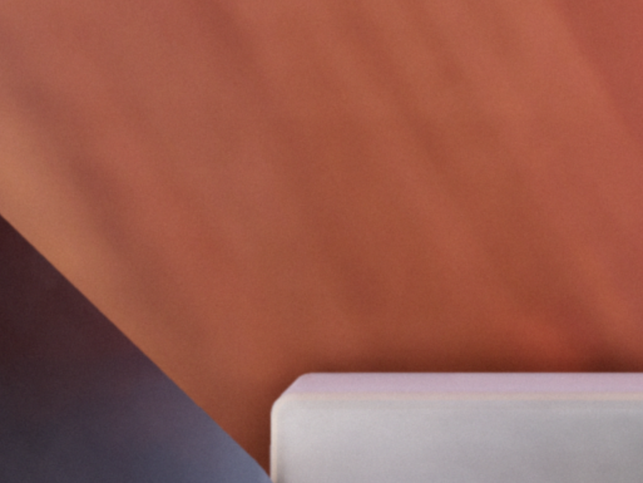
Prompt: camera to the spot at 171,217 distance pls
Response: 90 millimetres

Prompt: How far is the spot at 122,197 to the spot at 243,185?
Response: 8 millimetres

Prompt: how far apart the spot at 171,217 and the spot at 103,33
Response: 13 millimetres

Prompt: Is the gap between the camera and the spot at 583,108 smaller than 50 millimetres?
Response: No

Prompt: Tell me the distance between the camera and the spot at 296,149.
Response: 89 millimetres

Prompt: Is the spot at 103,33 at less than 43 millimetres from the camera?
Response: No

